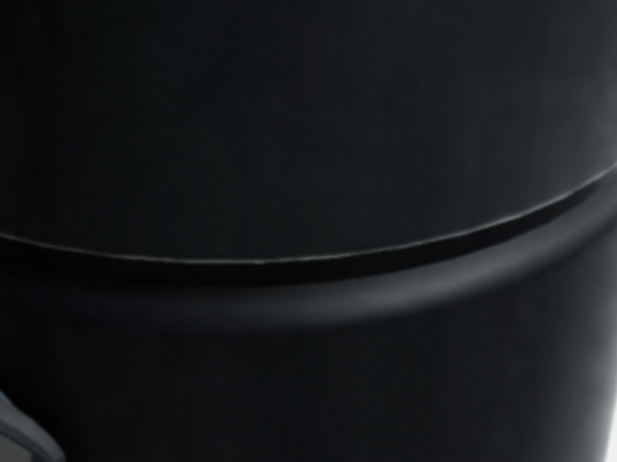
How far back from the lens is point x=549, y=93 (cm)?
approx. 6.4 centimeters

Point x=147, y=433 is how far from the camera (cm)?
approx. 6.6 centimeters

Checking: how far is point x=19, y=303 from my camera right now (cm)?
approx. 6.4 centimeters

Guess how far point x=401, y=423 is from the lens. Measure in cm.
approx. 6.9 centimeters

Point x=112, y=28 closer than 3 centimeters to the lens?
nope

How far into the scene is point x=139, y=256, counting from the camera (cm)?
approx. 6.2 centimeters

